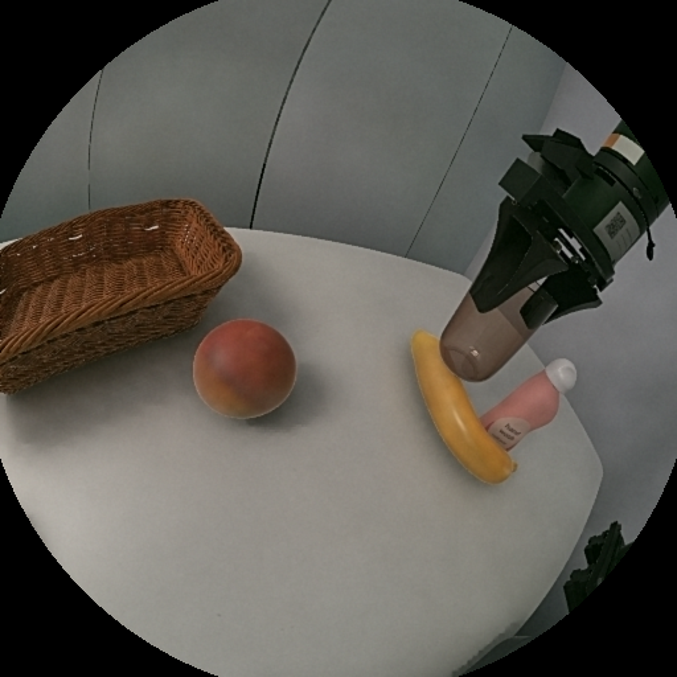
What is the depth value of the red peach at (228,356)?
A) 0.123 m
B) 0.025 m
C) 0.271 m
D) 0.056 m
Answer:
A) 0.123 m
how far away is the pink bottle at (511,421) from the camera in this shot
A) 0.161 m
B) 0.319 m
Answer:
A) 0.161 m
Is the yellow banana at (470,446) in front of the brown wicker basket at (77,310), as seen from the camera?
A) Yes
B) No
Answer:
B) No
